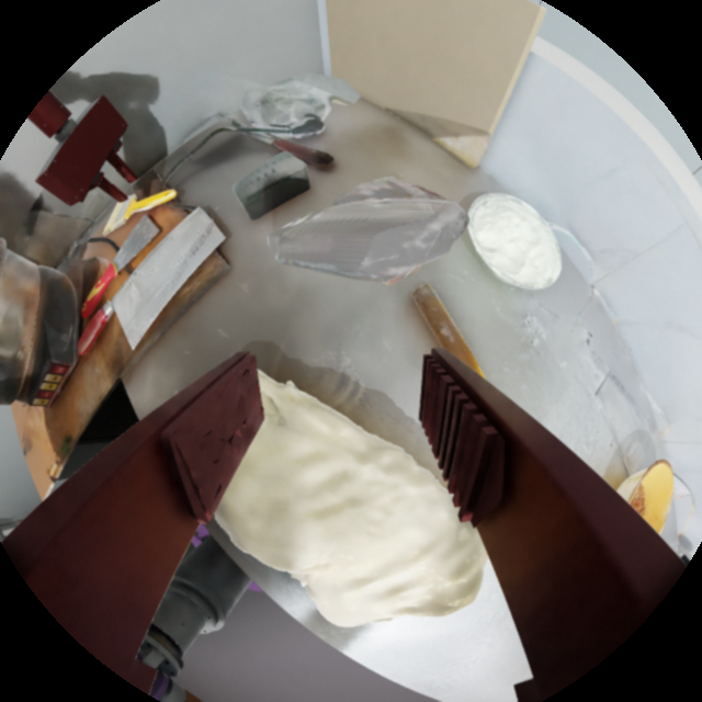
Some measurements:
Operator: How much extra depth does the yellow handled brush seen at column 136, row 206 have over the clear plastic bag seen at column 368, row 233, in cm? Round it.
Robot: around 13 cm
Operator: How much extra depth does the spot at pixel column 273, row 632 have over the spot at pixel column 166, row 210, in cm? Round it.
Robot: around 52 cm
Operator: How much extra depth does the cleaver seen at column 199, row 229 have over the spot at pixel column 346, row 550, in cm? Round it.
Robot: around 16 cm
